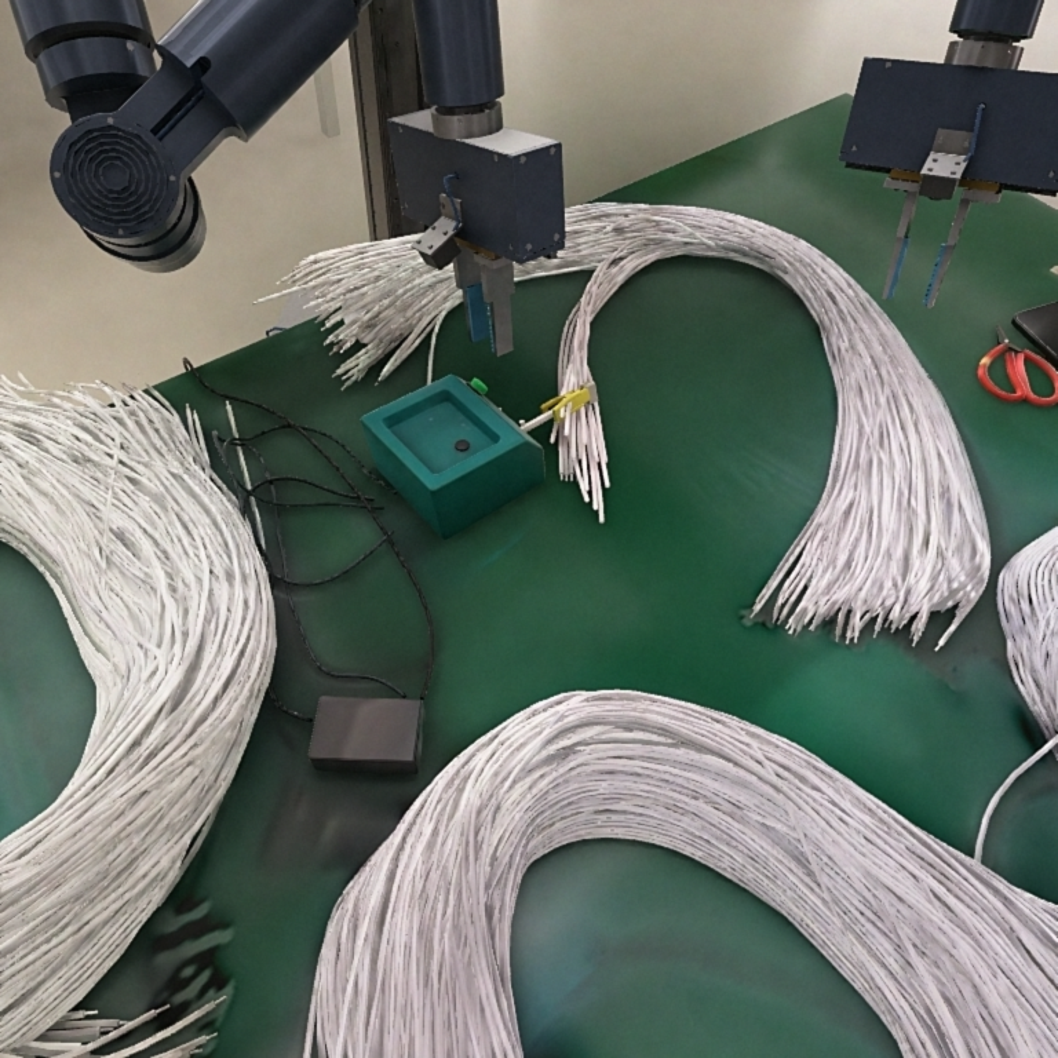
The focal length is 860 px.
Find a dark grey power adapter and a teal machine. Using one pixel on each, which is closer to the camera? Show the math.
Dark grey power adapter: pixel (347, 723), depth ≈ 57.8 cm
Teal machine: pixel (469, 469), depth ≈ 65.7 cm
Comparison: 57.8 < 65.7
Closer: dark grey power adapter
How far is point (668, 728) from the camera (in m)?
0.537
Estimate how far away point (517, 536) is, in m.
0.707
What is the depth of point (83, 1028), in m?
0.488
